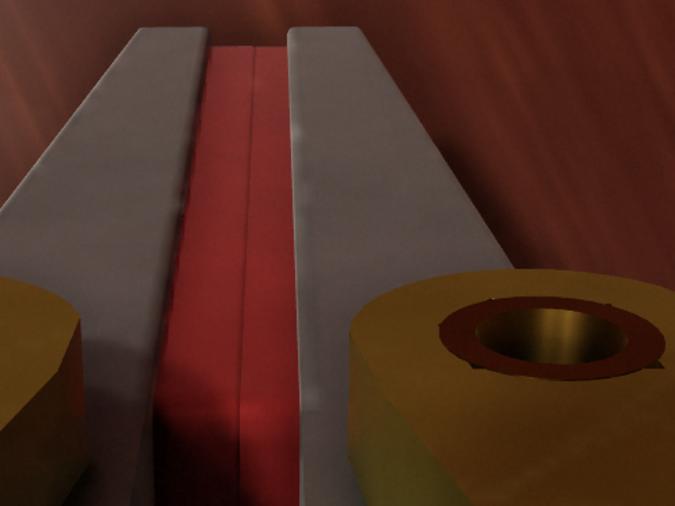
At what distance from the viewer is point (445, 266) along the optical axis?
6.5 centimetres

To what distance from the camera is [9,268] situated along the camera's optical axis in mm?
65

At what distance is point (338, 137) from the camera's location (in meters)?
0.083

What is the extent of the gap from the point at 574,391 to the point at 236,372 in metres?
0.018

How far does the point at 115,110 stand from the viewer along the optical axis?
88 mm

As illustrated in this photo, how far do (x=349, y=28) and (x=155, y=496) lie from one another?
5.7 centimetres

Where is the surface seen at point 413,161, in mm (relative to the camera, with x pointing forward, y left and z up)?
(79, -3, 4)

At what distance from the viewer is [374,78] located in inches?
3.73

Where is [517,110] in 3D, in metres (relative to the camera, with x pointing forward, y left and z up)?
(0.130, -0.014, 0.011)

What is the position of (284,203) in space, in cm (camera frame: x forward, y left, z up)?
(7.6, 0.2, 0.2)

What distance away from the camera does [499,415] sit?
4.1 centimetres

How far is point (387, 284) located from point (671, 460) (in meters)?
0.025

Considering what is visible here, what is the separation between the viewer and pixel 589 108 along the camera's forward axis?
0.130 m

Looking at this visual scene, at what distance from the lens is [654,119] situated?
13.0 cm

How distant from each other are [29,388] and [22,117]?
89 millimetres

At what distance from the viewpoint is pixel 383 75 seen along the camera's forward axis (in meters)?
0.095
